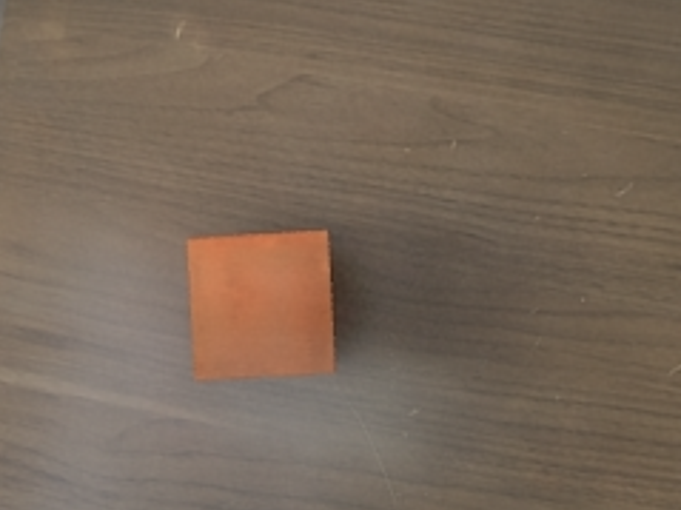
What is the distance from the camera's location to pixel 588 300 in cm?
24.4

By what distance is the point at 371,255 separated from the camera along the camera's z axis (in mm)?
236

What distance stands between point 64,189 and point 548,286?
0.239 meters

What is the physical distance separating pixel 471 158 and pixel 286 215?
3.64 inches

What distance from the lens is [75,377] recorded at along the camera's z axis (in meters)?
0.213

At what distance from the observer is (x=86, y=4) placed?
0.236m

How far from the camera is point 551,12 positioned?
0.258m

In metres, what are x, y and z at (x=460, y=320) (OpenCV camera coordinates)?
(0.055, 0.035, 0.236)

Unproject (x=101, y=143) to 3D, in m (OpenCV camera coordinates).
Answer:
(-0.119, -0.051, 0.228)

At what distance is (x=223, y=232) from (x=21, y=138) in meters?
0.109

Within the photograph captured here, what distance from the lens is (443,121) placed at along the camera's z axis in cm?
24.7

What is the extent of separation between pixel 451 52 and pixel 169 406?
0.713 ft

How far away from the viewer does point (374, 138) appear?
0.795 feet

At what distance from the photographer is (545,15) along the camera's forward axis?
0.846 feet
